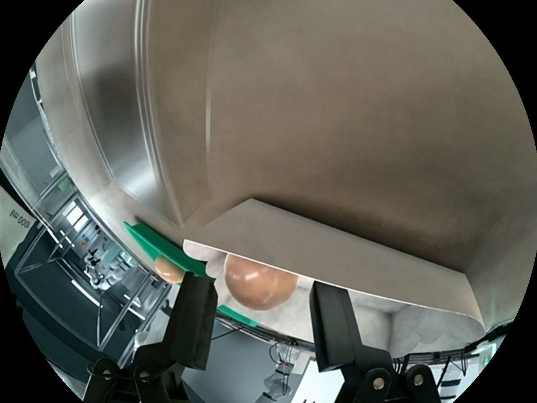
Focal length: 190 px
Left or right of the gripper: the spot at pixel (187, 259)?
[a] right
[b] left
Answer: b
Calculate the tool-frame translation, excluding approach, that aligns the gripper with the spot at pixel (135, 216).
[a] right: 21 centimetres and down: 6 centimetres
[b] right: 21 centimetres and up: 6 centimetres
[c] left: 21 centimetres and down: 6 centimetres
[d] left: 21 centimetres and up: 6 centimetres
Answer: c
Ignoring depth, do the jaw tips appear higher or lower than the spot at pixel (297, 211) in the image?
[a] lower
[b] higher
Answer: a
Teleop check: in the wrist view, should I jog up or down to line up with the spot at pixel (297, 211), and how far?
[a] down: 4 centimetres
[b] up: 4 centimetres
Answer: b
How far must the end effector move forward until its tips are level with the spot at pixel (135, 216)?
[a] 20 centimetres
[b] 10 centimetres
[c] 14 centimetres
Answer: c
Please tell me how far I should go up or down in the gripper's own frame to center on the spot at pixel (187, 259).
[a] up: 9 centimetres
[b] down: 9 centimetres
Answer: b
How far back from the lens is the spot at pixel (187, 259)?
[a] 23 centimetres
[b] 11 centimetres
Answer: a
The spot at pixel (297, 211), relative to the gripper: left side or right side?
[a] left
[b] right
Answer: b
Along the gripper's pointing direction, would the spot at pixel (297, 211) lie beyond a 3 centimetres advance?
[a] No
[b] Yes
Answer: a
